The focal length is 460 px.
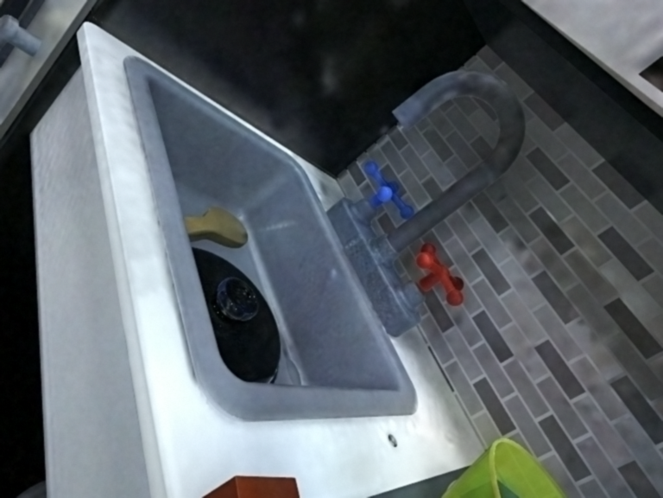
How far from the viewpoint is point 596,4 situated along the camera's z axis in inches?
10.23

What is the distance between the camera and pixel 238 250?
40.7 centimetres

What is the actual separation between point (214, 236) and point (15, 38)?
0.195 metres

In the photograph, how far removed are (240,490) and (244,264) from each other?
280mm

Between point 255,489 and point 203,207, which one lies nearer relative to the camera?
point 255,489

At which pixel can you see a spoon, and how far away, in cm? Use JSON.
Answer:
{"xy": [211, 229], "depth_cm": 37.3}

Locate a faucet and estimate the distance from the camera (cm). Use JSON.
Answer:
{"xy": [489, 92], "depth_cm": 32.0}

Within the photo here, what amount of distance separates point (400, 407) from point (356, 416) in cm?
5.3

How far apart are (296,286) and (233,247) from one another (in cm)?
6.6

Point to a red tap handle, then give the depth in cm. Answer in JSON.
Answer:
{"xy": [440, 271], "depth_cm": 34.4}

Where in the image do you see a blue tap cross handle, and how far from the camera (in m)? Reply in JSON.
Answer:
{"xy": [385, 189], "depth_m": 0.368}

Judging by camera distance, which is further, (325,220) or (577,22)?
(325,220)

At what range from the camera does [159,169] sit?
0.244 m

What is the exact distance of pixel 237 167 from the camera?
1.310 feet

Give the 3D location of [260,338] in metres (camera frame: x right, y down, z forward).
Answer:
(-0.049, 0.062, 0.320)

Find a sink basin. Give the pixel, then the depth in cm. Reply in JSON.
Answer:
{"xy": [303, 271], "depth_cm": 38.3}

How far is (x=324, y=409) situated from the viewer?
22.5cm

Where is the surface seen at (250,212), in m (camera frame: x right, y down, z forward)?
(-0.076, -0.034, 0.434)

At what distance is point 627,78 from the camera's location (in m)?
0.237

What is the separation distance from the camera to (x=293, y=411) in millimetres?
206

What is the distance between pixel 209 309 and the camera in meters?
0.296

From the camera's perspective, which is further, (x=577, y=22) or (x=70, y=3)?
(x=70, y=3)
